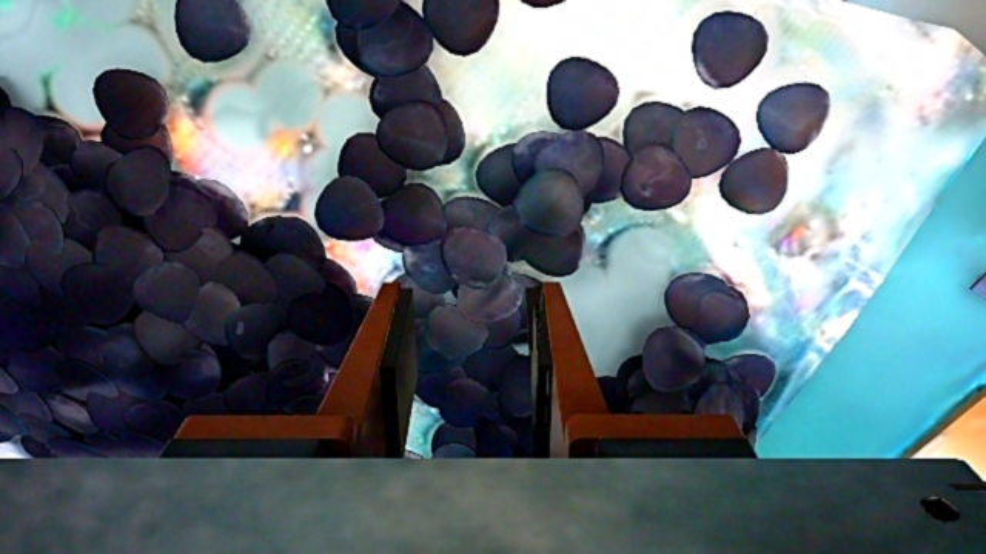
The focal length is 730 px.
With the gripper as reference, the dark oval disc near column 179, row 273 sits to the left.
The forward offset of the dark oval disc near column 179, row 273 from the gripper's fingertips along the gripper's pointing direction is three centimetres.
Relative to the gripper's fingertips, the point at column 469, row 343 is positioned zero centimetres to the left, three centimetres down and four centimetres forward.
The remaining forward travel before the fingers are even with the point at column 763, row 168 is four centimetres.
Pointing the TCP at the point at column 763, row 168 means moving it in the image up.
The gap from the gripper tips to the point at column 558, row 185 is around five centimetres.
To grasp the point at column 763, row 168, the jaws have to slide right.
